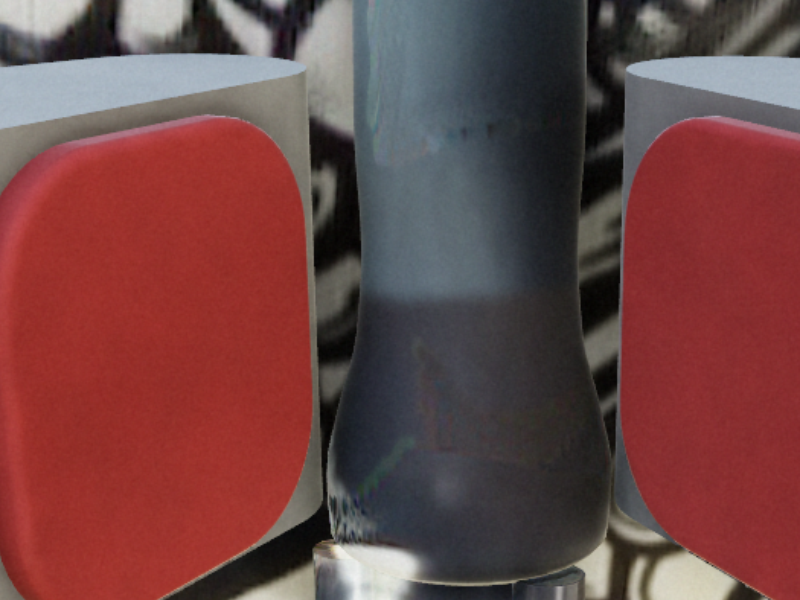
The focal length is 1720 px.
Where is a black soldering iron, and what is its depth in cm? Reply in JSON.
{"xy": [480, 118], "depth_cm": 12.3}
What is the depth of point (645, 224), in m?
0.122
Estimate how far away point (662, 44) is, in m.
0.140
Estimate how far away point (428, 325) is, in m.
0.128
